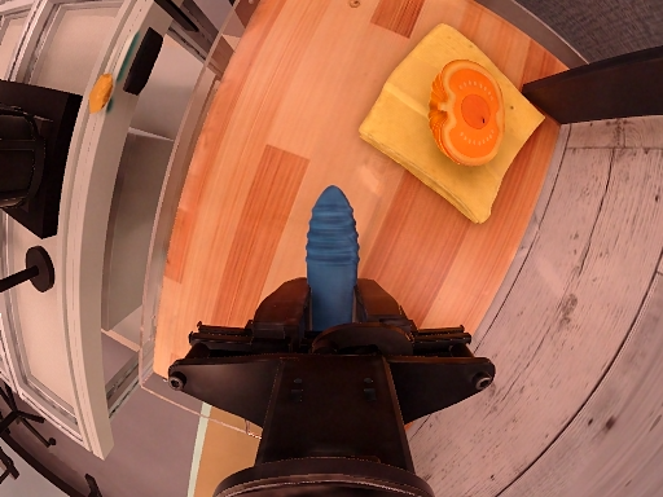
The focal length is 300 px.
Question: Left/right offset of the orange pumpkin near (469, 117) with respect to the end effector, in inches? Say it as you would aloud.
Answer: three inches to the right

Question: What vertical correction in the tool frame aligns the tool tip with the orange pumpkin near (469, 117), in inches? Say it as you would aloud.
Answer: four inches up

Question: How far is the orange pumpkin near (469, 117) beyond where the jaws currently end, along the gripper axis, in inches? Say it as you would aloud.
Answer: one inch

